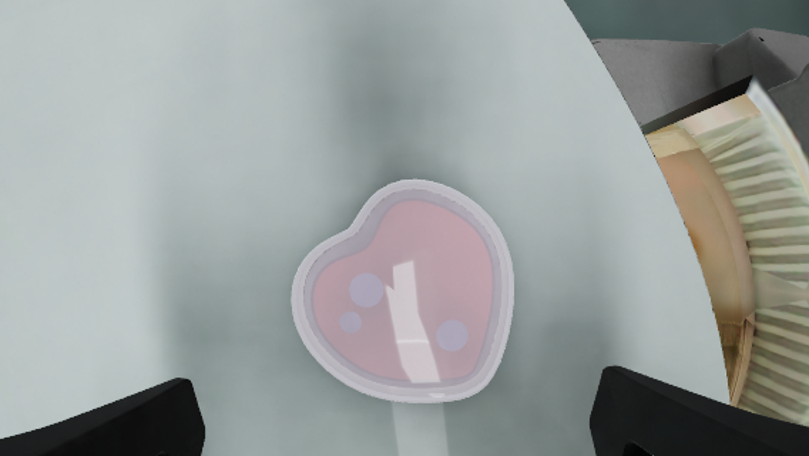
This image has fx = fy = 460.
**Could you tell me whether the pink heart-shaped container at (440, 282) would fit into a gap 5 inches wide?
Options: No | Yes**
Yes

**How far off is the pink heart-shaped container at (440, 282) from whoever took this picture?
Options: 6.9 inches | 4.1 inches**
4.1 inches

